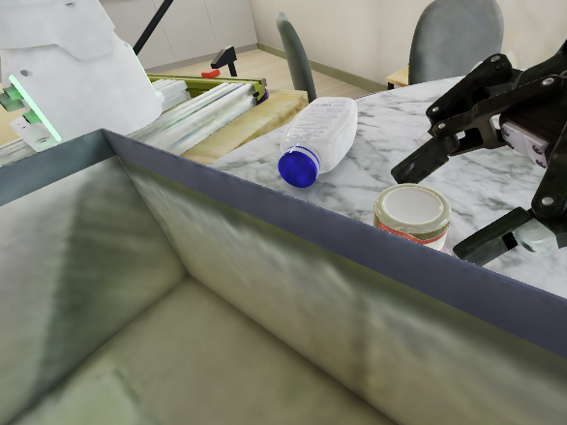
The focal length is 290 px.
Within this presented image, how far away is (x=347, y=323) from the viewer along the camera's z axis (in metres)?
0.10

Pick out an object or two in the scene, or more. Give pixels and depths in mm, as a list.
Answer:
- chair [292,39]: 703 mm
- bottle [337,116]: 296 mm

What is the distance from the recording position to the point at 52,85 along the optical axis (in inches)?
13.87

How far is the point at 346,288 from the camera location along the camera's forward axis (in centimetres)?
8.8

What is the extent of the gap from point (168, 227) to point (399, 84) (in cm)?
181.9

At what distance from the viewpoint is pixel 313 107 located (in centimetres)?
32.4

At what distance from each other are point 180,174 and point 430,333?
10.4 centimetres

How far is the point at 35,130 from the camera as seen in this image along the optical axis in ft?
1.40

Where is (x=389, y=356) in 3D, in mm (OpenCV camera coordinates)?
(37, 50, 95)

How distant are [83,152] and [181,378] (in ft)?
0.42

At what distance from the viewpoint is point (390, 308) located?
0.08 m

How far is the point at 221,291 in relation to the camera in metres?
0.19

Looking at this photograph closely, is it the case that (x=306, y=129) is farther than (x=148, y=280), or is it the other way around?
(x=306, y=129)

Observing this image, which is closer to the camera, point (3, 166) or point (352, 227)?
point (352, 227)

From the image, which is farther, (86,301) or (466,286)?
(86,301)

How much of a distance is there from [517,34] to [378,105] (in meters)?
1.51

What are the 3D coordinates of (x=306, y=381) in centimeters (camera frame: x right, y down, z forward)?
(1.3, 8.8, 14.9)

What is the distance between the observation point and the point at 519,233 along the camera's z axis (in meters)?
0.12
